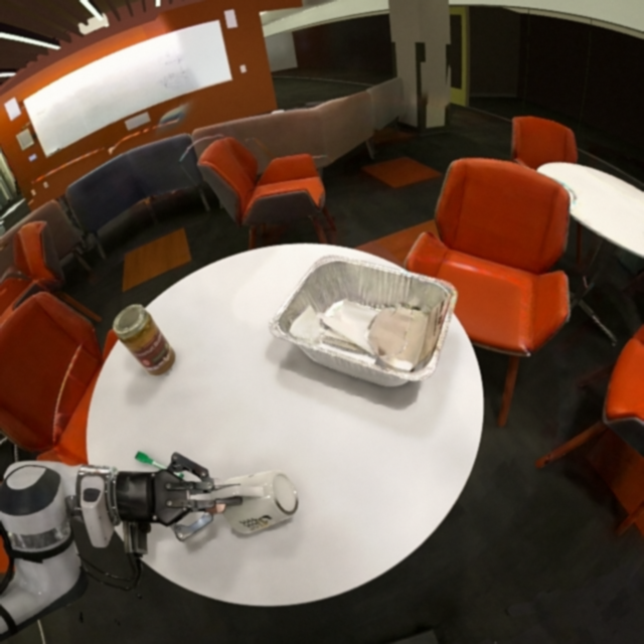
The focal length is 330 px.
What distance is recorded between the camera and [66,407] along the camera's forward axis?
985 millimetres

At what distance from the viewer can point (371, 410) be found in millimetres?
598

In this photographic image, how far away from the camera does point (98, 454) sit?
1.887 feet

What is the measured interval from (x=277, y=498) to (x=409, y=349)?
0.36 meters

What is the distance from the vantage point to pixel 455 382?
2.001 feet

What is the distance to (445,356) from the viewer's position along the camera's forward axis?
2.144 ft

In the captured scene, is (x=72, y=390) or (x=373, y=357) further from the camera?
(x=72, y=390)

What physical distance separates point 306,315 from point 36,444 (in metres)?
1.07

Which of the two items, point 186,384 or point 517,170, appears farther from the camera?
point 517,170

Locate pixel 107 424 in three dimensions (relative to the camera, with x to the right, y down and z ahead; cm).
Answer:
(-49.2, 23.4, 62.6)

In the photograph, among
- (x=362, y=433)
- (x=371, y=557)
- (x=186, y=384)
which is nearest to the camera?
(x=371, y=557)

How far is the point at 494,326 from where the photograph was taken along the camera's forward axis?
103.1 centimetres

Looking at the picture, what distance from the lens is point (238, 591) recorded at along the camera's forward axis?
39.6cm

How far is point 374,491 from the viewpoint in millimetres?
495

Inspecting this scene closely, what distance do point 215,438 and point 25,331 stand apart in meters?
0.94

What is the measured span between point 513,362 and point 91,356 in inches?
64.85

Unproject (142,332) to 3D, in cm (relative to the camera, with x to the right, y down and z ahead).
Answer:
(-36.7, 2.2, 61.1)
